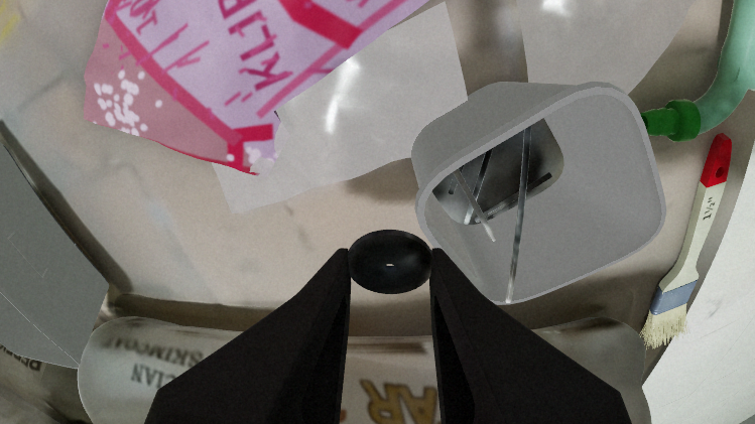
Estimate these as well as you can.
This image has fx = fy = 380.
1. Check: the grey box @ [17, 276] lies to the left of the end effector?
yes
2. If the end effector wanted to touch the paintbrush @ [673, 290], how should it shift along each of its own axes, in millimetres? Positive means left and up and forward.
(-210, -100, 56)
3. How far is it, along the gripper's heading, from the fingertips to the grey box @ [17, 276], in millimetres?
13
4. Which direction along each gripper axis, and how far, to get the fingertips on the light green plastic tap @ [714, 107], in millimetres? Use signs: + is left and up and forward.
(-155, 44, 42)
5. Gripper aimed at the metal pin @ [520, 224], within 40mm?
no
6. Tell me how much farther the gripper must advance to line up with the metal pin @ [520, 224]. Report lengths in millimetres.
32
